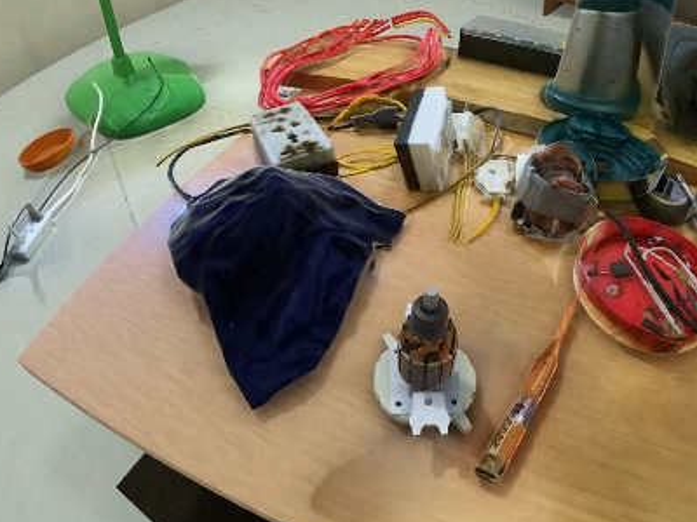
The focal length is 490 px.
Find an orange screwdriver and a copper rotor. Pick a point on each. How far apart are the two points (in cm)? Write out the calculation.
Orange screwdriver: at (532, 388), depth ≈ 24.9 cm
Copper rotor: at (420, 362), depth ≈ 22.5 cm
Gap in the image plane ≈ 6.4 cm
Depth gap = 24.9 − 22.5 = 2.4 cm
Straight-line distance = √(gap in the image plane² + depth gap²) = √(6.4² + 2.4²) = 6.8 cm
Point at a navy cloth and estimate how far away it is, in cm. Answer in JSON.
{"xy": [262, 267], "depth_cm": 27.1}
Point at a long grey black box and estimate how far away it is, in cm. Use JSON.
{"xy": [497, 33], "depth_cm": 49.6}
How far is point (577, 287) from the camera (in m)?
0.305
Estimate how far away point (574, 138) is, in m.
0.418
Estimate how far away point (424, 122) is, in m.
0.380
